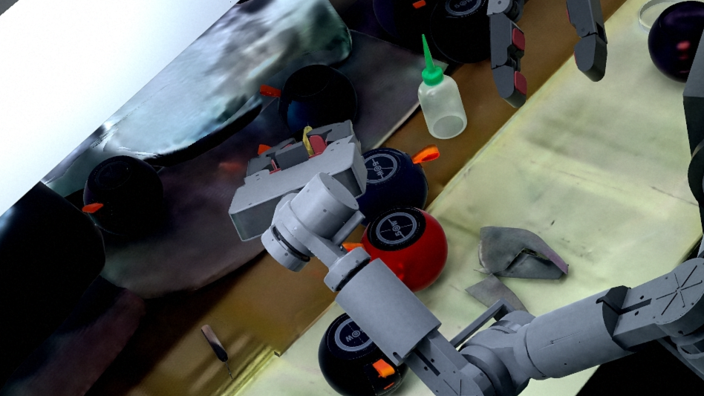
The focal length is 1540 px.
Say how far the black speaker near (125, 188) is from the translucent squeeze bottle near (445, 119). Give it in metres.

0.53 m

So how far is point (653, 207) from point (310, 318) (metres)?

0.54 m

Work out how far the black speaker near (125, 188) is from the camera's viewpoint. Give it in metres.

2.50 m

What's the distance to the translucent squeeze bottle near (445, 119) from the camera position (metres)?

2.48 m

